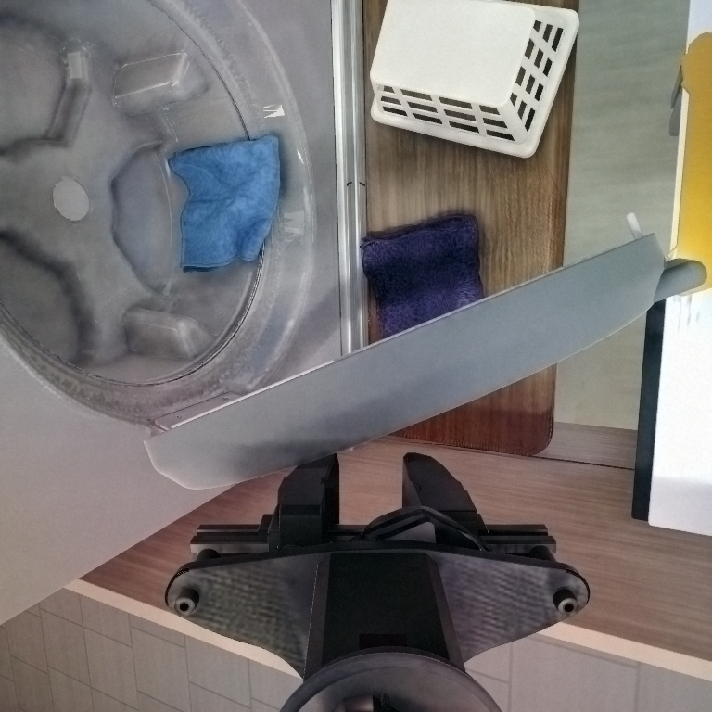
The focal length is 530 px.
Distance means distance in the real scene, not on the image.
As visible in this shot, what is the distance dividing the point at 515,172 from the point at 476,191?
0.110 feet

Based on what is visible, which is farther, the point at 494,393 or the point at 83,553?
the point at 494,393

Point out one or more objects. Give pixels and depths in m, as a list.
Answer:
- washing machine door (320, 426): 0.152 m
- blue cloth (235, 219): 0.396 m
- white plastic basket (473, 37): 0.365 m

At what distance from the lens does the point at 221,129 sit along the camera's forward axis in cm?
40.4

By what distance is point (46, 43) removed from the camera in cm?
34.8

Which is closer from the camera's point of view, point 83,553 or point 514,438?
point 83,553

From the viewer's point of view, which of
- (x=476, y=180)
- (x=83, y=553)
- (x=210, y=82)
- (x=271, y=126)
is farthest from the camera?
(x=476, y=180)

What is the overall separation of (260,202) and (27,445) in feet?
0.769

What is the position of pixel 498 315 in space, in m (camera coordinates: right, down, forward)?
(0.039, -0.011, 0.146)

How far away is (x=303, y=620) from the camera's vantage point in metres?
0.127

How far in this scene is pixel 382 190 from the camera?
0.481 m

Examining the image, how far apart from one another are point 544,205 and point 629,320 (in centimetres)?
27.6

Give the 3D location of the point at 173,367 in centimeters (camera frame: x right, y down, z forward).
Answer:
(-12.7, 0.8, 36.8)

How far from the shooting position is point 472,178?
0.444 meters

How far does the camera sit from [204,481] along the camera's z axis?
18.6cm

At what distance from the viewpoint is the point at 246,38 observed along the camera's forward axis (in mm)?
354

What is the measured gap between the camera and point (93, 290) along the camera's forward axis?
37.1cm

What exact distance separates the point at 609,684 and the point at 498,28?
60.76 inches
